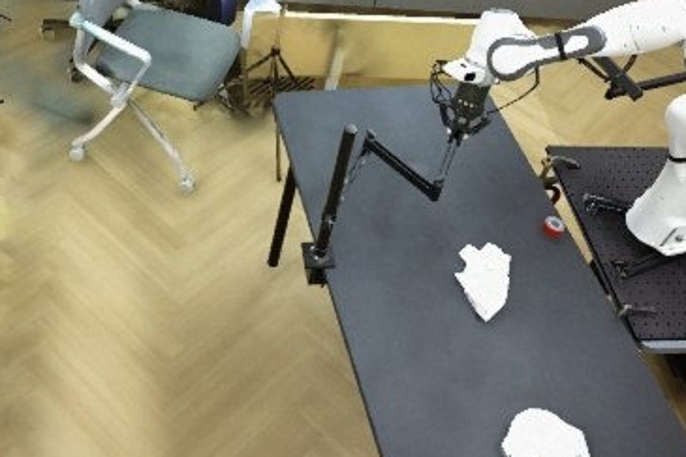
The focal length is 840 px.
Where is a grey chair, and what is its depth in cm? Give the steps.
Position in the image: (183, 42)
Endpoints: (69, 19), (231, 67)
Apparent span = √((231 - 69)² + (67 - 19)²) = 169 px
Physical span ≈ 59.8 cm
Depth = focal length × physical span / apparent span = 840 × 59.8 / 169 = 297.2 cm
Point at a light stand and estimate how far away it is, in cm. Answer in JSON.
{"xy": [273, 78], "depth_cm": 326.1}
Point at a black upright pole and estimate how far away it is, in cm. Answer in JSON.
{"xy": [320, 256], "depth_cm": 205.7}
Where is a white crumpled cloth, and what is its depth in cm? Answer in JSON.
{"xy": [480, 288], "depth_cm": 202.3}
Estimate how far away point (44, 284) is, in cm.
278.3
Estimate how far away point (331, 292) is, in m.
2.010
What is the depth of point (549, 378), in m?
1.905
